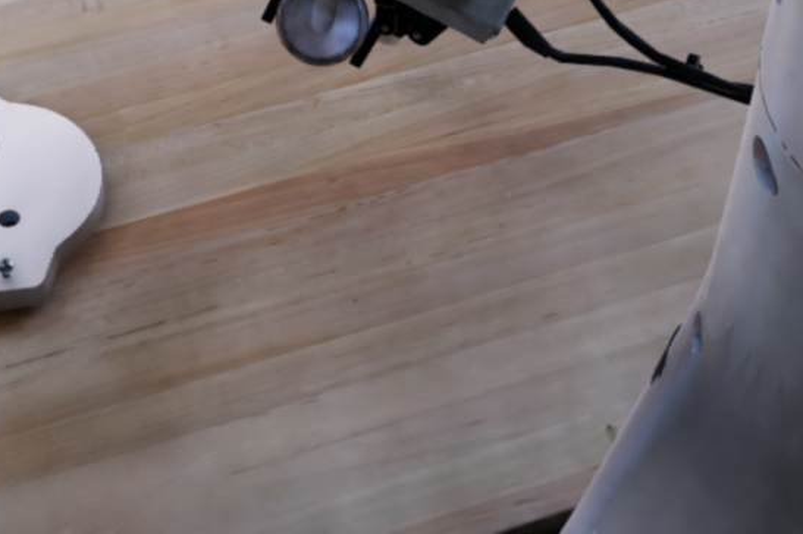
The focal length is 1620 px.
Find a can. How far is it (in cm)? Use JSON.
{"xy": [317, 21], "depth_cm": 91.4}
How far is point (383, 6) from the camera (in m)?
0.906
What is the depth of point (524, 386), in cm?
100.1
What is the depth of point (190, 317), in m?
1.040
